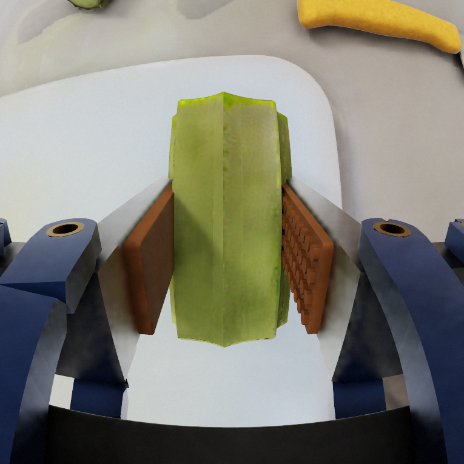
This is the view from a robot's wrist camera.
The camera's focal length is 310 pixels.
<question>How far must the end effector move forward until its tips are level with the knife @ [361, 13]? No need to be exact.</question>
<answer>approximately 3 inches</answer>
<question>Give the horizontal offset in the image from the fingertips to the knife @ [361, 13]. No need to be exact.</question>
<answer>right: 3 inches</answer>
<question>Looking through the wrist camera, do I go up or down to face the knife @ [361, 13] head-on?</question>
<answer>up</answer>
